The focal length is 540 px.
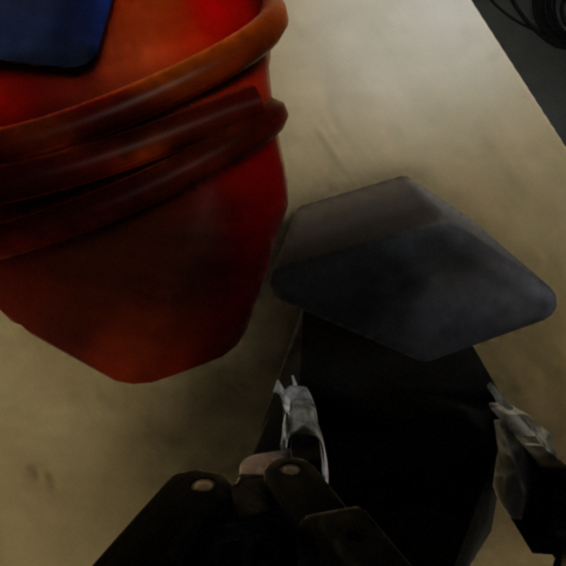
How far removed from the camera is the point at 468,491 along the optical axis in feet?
0.47

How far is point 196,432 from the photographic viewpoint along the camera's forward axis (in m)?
0.26

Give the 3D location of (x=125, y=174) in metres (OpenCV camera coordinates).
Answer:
(-0.026, -0.018, 0.090)

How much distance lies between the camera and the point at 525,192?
0.21 m

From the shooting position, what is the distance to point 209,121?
0.285ft

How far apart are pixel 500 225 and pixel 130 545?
0.609ft

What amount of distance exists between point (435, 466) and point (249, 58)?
11.4 centimetres

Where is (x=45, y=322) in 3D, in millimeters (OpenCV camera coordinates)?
(-43, 7, 98)

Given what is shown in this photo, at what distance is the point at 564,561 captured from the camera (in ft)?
0.35

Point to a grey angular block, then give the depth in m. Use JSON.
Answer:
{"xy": [332, 262], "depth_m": 0.135}

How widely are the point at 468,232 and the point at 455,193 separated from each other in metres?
0.09

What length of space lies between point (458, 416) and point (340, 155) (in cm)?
11.2

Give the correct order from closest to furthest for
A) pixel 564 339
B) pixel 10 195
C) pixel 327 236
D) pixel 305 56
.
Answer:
pixel 10 195 < pixel 327 236 < pixel 305 56 < pixel 564 339

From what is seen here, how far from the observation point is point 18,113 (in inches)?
3.68

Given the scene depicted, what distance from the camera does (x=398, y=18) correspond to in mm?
199

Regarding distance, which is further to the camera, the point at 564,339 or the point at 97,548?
the point at 97,548

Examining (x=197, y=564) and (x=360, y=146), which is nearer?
(x=197, y=564)

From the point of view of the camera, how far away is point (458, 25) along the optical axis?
199 millimetres
